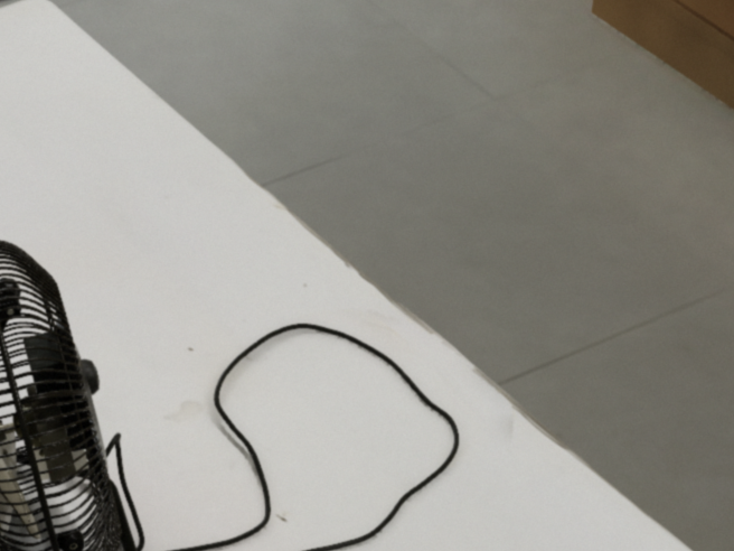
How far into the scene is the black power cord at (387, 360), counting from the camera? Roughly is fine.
Around 3.4 m
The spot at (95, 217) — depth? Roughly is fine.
Around 3.5 m
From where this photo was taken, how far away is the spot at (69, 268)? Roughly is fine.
Around 3.5 m
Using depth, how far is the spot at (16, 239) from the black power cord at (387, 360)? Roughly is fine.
Around 0.4 m
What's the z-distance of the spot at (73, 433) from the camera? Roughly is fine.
Around 3.0 m
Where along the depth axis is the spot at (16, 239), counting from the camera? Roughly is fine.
Around 3.5 m
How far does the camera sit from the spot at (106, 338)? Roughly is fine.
Around 3.4 m
